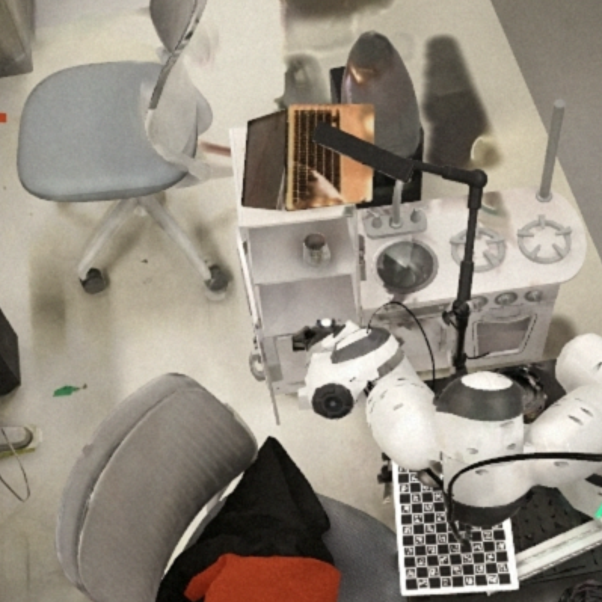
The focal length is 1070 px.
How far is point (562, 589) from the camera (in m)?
1.927
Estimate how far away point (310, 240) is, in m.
2.487
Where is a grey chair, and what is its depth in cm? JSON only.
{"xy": [199, 447], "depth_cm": 207.2}
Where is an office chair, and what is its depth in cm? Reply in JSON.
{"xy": [61, 154], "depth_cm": 288.4}
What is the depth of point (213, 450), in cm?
210.0
